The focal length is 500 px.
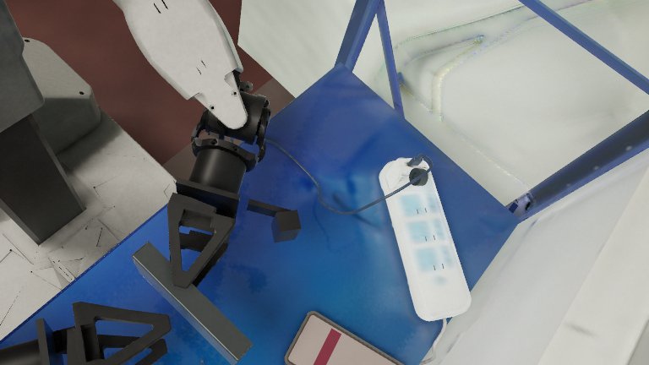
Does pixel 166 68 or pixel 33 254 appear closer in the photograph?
pixel 166 68

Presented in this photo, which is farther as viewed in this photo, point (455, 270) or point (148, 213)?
point (148, 213)

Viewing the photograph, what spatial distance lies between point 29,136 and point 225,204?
460 millimetres

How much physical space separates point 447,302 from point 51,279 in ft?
2.72

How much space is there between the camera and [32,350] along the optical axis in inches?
16.73

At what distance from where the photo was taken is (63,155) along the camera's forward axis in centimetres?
116.3

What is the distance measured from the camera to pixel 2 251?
1.05 m

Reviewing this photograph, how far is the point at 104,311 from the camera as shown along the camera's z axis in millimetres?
422

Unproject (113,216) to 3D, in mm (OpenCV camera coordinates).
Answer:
(-478, 78, 1135)

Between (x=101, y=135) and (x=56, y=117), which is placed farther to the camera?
(x=101, y=135)

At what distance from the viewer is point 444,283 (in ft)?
2.29

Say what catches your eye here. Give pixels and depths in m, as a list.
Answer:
- white power strip [439, 264]: 0.709 m
- black cable [422, 177]: 0.631 m
- dark grey rectangular casing [211, 338]: 0.479 m

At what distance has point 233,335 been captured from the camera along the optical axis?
47.1 cm

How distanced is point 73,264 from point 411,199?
763 millimetres

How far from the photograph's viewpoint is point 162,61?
0.54 metres

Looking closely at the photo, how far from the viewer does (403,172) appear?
69.2 centimetres

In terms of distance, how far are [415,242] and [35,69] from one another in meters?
0.89

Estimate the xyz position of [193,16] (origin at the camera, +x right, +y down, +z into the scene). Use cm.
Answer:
(-14.0, -17.8, 53.8)
